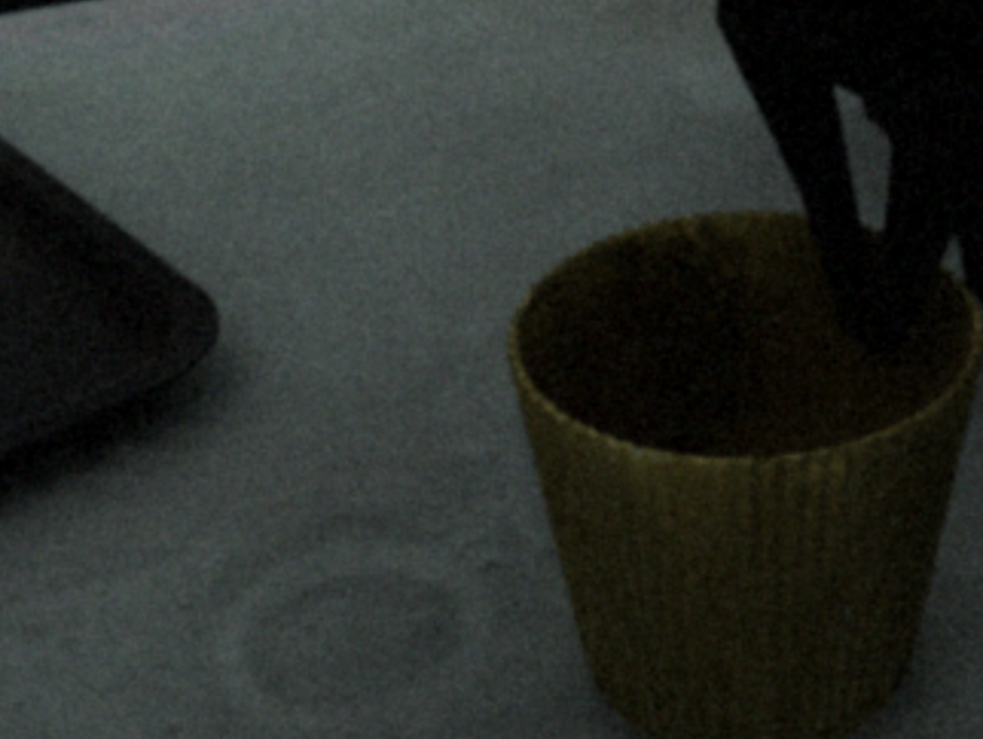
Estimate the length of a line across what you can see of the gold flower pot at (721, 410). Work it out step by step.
Physical size ≈ 12.3 cm
Edge pixels: (652, 738), (777, 211)
Size in the image = √((777 − 652)² + (738 − 211)²) = 542 px
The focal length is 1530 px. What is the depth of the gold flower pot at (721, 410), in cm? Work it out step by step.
Depth = focal length × physical size ÷ size in the image = 1530 × 12.3 ÷ 542 = 34.7 cm
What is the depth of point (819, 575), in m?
0.30
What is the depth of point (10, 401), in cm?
47.5
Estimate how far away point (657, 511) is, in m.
0.29
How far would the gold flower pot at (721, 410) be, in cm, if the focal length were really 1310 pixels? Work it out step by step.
Depth = focal length × physical size ÷ size in the image = 1310 × 12.3 ÷ 542 = 29.7 cm
